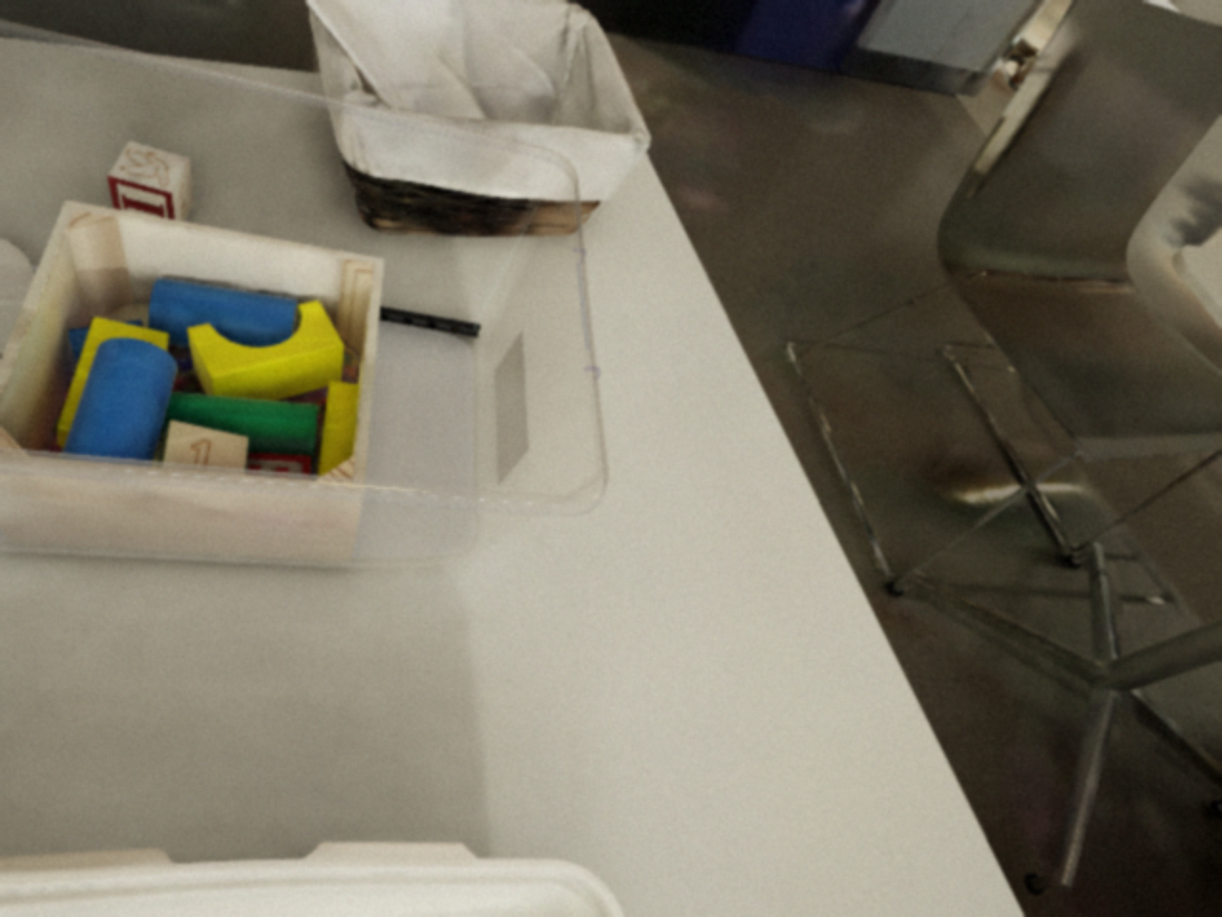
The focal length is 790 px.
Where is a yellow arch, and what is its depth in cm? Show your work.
Position in the image: (285, 369)
Endpoints: (195, 371), (341, 340)
Size in pixels = sqrt((341 - 195)**2 + (371 - 340)**2) = 149 px
Actual size ~ 6.6 cm
Distance from the camera = focal length * actual size / size in pixels = 790 * 6.6 / 149 = 35.0 cm
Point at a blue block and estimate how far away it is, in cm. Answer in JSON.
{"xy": [123, 409], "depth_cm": 29.8}
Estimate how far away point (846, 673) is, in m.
0.426
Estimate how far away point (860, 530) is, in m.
1.499
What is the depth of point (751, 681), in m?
0.403
